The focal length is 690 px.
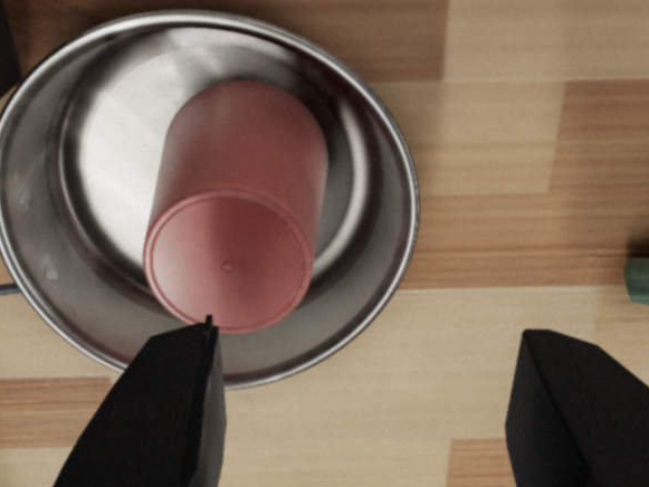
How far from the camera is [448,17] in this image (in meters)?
0.164

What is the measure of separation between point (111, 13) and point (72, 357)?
0.105 m

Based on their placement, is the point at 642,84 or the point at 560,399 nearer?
the point at 560,399

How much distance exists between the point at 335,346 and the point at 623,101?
0.313 ft

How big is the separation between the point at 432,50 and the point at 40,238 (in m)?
0.106

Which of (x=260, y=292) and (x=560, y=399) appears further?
(x=260, y=292)

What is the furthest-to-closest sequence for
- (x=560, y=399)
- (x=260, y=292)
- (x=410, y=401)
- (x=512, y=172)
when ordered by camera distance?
1. (x=410, y=401)
2. (x=512, y=172)
3. (x=260, y=292)
4. (x=560, y=399)

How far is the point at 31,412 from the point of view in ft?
0.721

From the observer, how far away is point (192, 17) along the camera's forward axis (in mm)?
132

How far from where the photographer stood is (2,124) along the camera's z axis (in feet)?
0.463

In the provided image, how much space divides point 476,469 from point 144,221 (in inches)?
5.56

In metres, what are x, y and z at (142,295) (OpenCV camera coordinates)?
(-0.051, 0.015, 0.194)

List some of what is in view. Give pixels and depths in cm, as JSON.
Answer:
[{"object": "red cup", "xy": [226, 169], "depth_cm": 13.0}]

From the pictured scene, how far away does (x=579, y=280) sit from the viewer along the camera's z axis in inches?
7.94

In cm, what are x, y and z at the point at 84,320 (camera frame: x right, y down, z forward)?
(-6.1, 1.9, 17.3)

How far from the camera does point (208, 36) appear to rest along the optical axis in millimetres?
162

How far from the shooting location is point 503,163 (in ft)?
0.601

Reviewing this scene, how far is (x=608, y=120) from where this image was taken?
0.585ft
